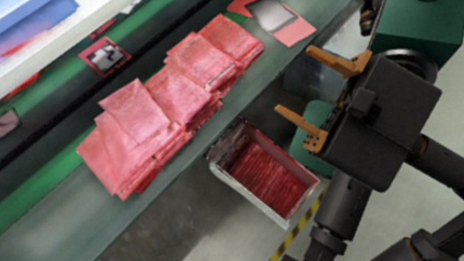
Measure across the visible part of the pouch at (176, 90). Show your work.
Actual size ≈ 17.6 cm
Edge pixels: (162, 107), (188, 79)
Size in the image = √((188 - 162)² + (107 - 79)²) = 38 px
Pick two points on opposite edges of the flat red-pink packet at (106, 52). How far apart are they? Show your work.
Actual size ≈ 19.5 cm
Edge pixels: (93, 68), (115, 44)
Size in the image = √((115 - 93)² + (68 - 44)²) = 33 px
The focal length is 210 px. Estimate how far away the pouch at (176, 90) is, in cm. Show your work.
Distance = focal length · actual size / size in the image = 210 · 17.6 / 38 = 97.3 cm
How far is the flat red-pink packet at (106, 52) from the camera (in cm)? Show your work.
Distance = focal length · actual size / size in the image = 210 · 19.5 / 33 = 124.1 cm
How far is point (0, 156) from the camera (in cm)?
107.2
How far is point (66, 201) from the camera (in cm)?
93.9
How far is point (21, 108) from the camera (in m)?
1.179
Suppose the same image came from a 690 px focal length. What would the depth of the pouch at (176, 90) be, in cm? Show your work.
Distance = focal length · actual size / size in the image = 690 · 17.6 / 38 = 319.6 cm
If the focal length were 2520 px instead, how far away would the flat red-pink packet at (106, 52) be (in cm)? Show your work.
Distance = focal length · actual size / size in the image = 2520 · 19.5 / 33 = 1489.1 cm
